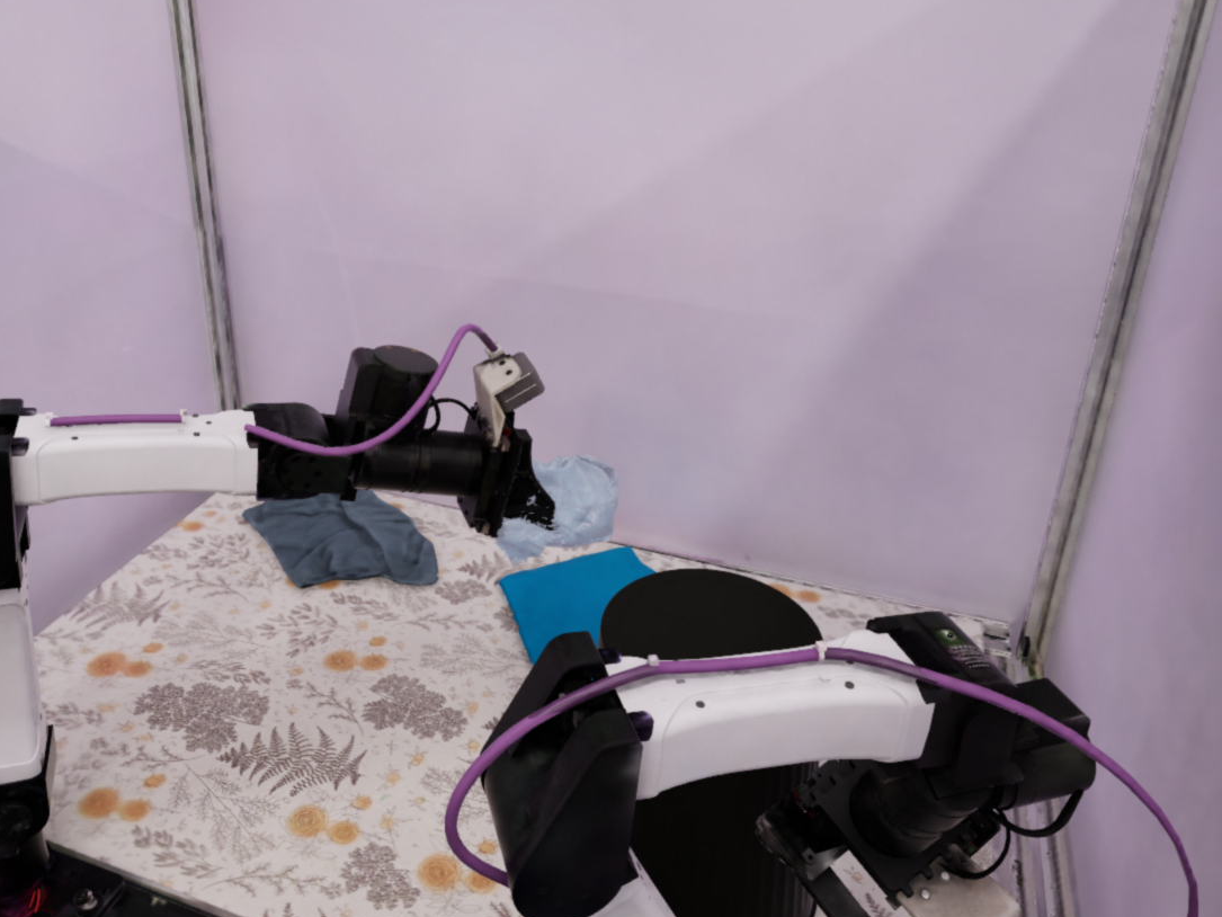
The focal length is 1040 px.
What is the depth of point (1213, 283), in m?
0.89
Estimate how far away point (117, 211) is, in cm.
140.3
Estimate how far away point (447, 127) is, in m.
1.38
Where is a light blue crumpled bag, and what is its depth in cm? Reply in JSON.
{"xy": [568, 480], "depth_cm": 93.2}
